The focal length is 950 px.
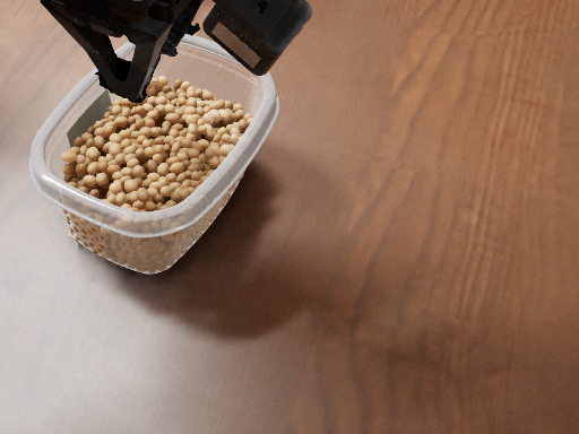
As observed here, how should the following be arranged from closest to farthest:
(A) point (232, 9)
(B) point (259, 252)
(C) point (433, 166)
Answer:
1. (A) point (232, 9)
2. (B) point (259, 252)
3. (C) point (433, 166)

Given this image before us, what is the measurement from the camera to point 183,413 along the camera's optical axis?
546 mm

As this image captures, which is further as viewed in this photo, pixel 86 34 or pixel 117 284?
pixel 117 284

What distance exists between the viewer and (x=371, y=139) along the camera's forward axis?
69.2 centimetres

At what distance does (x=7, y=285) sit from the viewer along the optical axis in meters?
0.59

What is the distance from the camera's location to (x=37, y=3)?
2.518 feet

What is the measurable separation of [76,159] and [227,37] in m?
0.17

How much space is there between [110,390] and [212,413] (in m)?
0.06

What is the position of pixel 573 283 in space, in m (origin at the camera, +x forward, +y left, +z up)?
(0.620, -0.186, -0.043)

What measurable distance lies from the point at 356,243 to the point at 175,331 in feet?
0.45

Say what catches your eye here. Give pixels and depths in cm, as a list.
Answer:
- beans (103,127): 61.0 cm
- clear plastic container (253,89): 62.8 cm

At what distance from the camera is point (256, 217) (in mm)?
640

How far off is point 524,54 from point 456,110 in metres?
0.09

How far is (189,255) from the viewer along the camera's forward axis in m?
0.62

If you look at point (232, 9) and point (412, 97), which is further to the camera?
point (412, 97)

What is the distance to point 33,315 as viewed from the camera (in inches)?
22.88

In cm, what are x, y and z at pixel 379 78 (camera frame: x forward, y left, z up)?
(73.4, -7.0, 10.7)

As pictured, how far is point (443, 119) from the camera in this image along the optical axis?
710 millimetres
